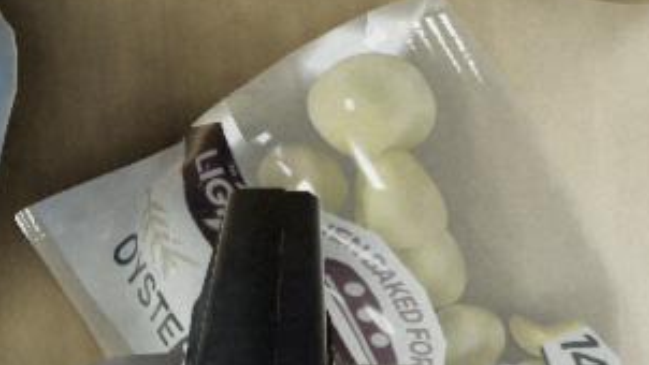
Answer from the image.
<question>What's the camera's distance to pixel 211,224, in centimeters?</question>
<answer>Approximately 12.2 centimeters.</answer>
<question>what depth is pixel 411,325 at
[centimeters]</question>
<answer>Somewhere near 12.6 centimeters.</answer>
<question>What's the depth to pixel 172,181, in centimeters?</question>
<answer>Somewhere near 12.6 centimeters.</answer>
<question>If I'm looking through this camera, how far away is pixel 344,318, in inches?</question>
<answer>It's about 4.9 inches away.</answer>
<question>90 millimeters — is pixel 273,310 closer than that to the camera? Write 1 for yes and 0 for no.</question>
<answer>1</answer>
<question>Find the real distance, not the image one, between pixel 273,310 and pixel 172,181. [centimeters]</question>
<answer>My estimate is 6.8 centimeters.</answer>
